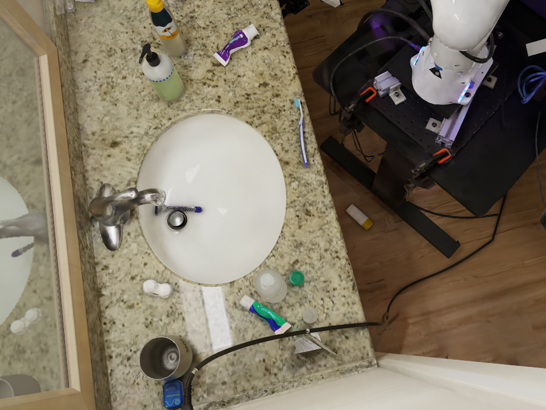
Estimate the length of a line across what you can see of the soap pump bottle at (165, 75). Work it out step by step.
Actual size ≈ 6.6 cm
Edge pixels: (151, 84), (176, 70)
Apparent size = √((176 - 151)² + (84 - 70)²) = 29 px
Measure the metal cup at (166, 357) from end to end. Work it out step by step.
Actual size ≈ 10.5 cm
Edge pixels: (139, 357), (192, 357)
Apparent size = 192 - 139 = 53 px
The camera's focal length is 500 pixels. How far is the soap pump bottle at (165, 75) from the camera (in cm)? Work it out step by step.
Distance = focal length × actual size / apparent size = 500 × 6.6 / 29 = 113.8 cm
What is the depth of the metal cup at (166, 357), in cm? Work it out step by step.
Distance = focal length × actual size / apparent size = 500 × 10.5 / 53 = 99.1 cm
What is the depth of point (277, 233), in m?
1.21
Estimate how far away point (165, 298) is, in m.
1.08
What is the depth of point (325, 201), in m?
1.14
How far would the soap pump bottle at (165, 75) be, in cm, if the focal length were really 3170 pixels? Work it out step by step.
Distance = focal length × actual size / apparent size = 3170 × 6.6 / 29 = 721.4 cm
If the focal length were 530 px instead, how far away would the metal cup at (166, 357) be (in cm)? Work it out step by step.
Distance = focal length × actual size / apparent size = 530 × 10.5 / 53 = 105.0 cm
